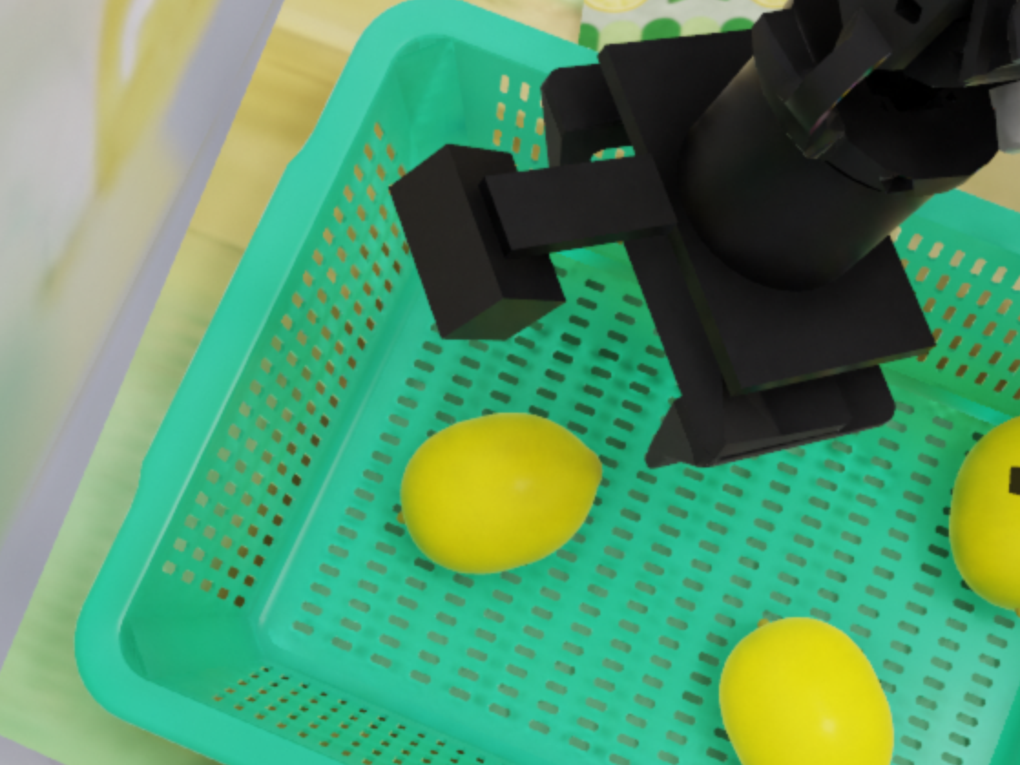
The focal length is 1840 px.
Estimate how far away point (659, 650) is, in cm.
68.8
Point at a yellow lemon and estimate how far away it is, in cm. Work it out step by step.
Position in the image: (546, 486)
Edge pixels: (399, 492), (596, 492)
Span in the image = 596 − 399 = 197 px
True span ≈ 7.1 cm
Distance from the camera = focal length × true span ÷ span in the image = 1840 × 7.1 ÷ 197 = 66.3 cm
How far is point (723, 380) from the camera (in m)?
0.485
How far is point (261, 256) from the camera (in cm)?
61.7
